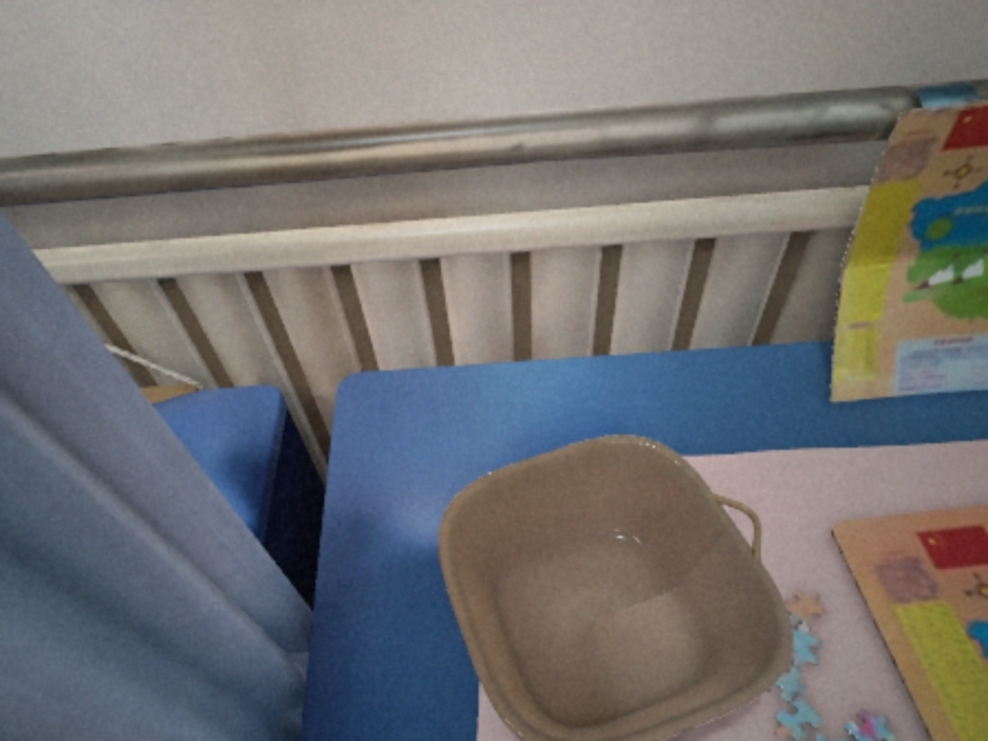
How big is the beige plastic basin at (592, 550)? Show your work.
Real span: about 21.0 cm
Edges: (465, 643), (760, 544)
Span in pixels = sqrt((760 - 465)^2 + (643 - 544)^2) = 311 px
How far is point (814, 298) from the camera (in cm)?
64.1
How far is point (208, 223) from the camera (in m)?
0.634
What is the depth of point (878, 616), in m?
0.486
